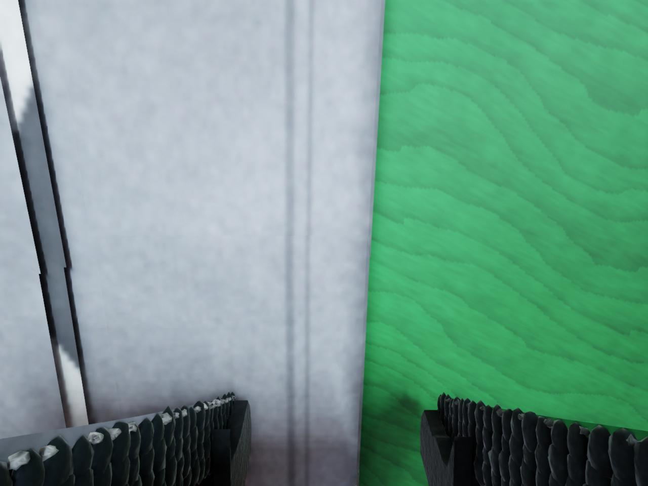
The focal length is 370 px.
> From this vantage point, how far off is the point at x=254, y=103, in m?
Approximately 0.08 m.
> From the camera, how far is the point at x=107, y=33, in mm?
That's 71 mm.
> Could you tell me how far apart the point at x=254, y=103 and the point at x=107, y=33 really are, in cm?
Close to 3 cm.
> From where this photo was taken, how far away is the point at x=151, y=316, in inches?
About 3 in from the camera.
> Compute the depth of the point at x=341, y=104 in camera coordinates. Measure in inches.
Its depth is about 3 in.
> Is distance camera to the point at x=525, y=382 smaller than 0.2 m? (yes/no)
Yes
